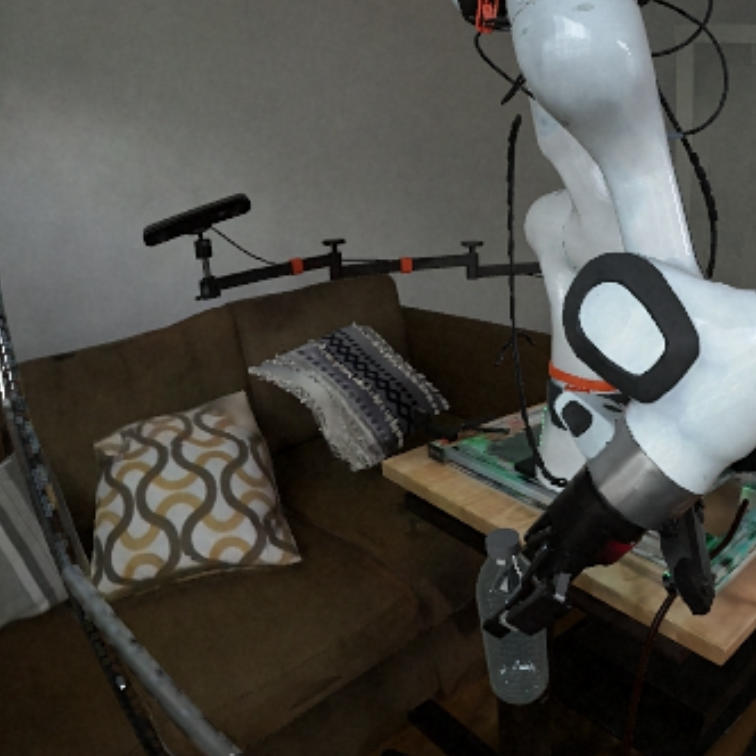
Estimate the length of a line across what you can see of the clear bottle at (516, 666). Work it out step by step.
True size ~ 6.0 cm
Endpoints: (487, 667), (548, 665)
Apparent size = sqrt((548 - 487)**2 + (667 - 665)**2) = 61 px
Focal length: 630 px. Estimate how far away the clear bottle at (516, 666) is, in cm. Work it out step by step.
Distance from the camera = focal length * true size / apparent size = 630 * 6.0 / 61 = 62.0 cm
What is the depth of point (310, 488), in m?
1.53
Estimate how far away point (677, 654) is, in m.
0.68
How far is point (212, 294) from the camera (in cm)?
90.6
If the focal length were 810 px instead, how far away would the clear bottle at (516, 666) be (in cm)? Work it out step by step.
Distance from the camera = focal length * true size / apparent size = 810 * 6.0 / 61 = 79.7 cm
